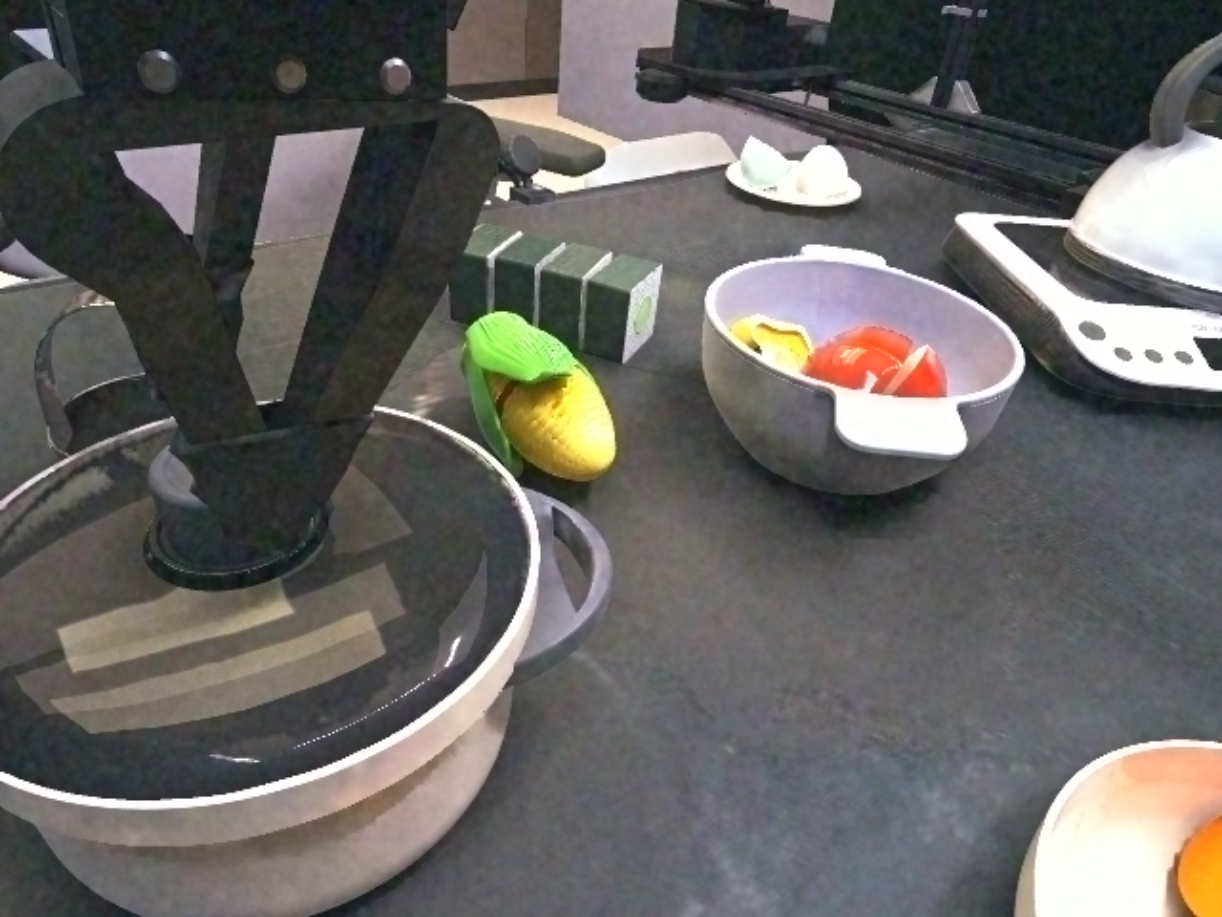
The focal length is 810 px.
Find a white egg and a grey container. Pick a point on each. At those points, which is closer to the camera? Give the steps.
White egg: at (816, 182), depth ≈ 58.5 cm
Grey container: at (841, 281), depth ≈ 35.3 cm
Comparison: 35.3 < 58.5
Closer to the camera: grey container
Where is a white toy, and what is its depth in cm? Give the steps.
Location: (766, 159)
Edges: (740, 152), (782, 180)
Size in the image = √((782 − 740)² + (180 − 152)²) = 50 px
Physical size ≈ 3.6 cm
Distance = focal length × physical size ÷ size in the image = 810 × 3.6 ÷ 50 = 58.3 cm
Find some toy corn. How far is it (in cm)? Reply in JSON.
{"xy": [516, 339], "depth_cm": 28.2}
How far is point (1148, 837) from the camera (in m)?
0.189
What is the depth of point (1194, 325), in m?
0.379
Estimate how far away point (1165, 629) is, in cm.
25.8
